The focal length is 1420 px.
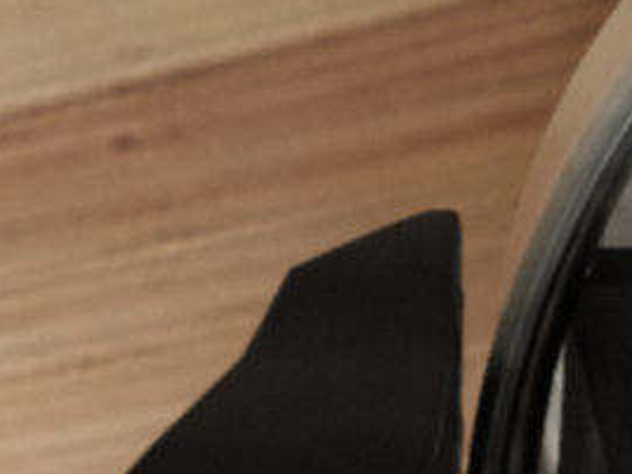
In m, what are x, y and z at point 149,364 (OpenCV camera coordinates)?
(-0.017, 0.013, 0.153)

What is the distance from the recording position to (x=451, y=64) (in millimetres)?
135

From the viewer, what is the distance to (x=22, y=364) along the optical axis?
0.154 meters

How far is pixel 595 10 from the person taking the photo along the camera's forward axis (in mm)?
132

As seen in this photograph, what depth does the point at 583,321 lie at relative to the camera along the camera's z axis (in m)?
0.079

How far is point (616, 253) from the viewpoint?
8.6 cm

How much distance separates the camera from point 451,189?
0.462 ft

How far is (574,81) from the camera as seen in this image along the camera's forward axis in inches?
3.54

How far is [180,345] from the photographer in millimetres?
151

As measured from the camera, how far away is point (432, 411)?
0.217 feet
